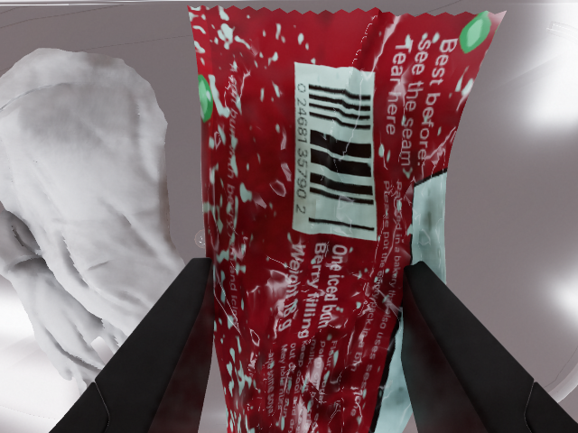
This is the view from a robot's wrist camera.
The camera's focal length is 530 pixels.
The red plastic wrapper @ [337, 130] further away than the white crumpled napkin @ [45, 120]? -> no
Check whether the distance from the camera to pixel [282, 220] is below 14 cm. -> yes
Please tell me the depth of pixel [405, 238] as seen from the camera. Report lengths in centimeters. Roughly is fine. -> about 10 cm
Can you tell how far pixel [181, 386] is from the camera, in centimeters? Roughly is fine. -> about 8 cm
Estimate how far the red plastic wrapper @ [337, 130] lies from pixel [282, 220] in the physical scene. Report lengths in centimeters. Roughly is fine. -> about 2 cm
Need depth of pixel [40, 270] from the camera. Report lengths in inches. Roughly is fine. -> about 6 in
